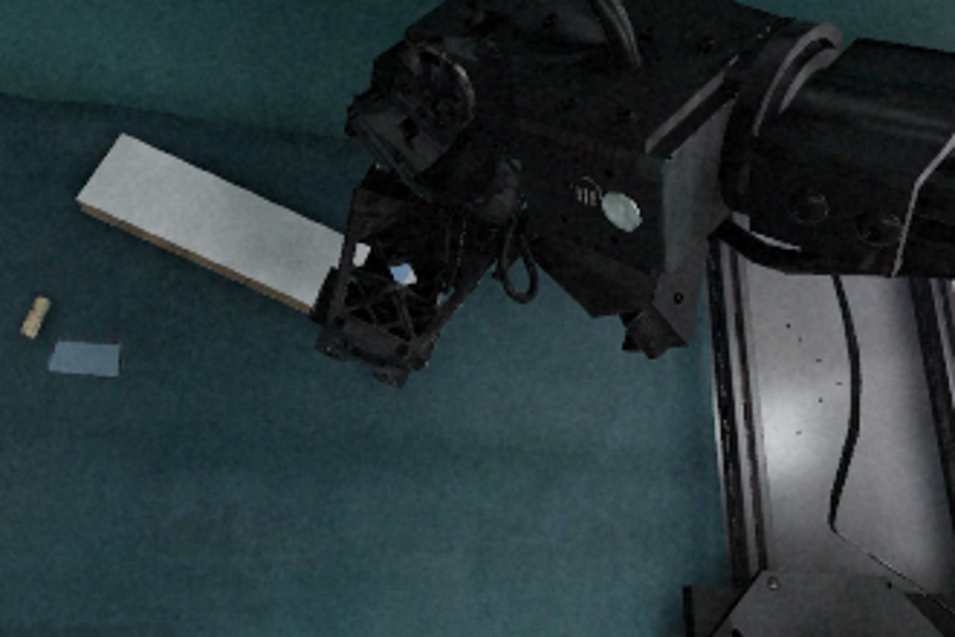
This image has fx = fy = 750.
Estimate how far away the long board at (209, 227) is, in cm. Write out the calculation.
True size: about 5.5 cm
Edge pixels: (194, 260), (230, 182)
Apparent size = sqrt((230 - 194)^2 + (260 - 182)^2) = 86 px
Depth = focal length * true size / apparent size = 750 * 5.5 / 86 = 48.0 cm
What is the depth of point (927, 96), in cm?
15.5
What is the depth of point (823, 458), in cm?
51.6
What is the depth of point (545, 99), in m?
0.179
